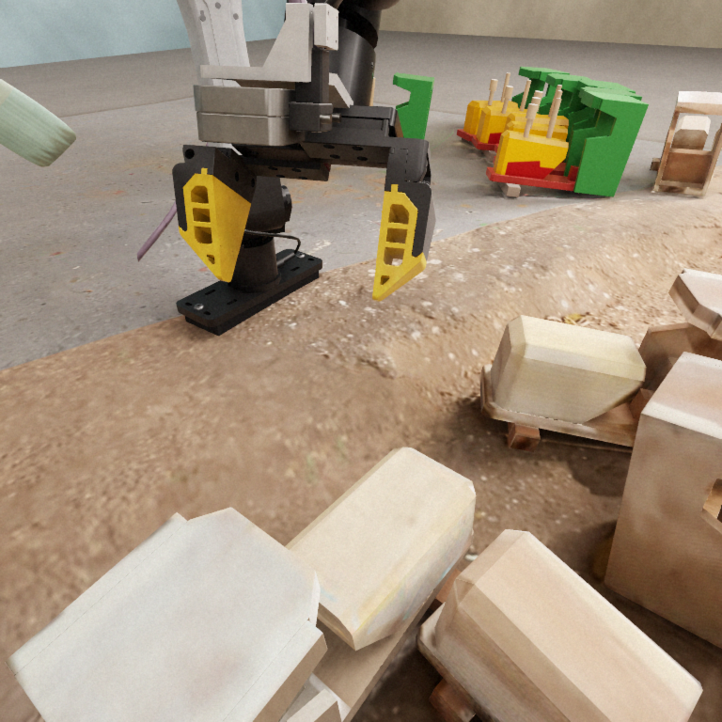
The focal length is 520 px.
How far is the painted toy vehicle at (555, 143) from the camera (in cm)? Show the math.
Physical size ~ 24.2 cm
Opposite edges: (499, 143), (634, 143)
Apparent size = 634 - 499 = 135 px
Depth = focal length * physical size / apparent size = 520 * 24.2 / 135 = 93.2 cm
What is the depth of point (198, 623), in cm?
21.5
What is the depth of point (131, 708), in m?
0.193
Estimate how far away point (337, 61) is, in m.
0.289
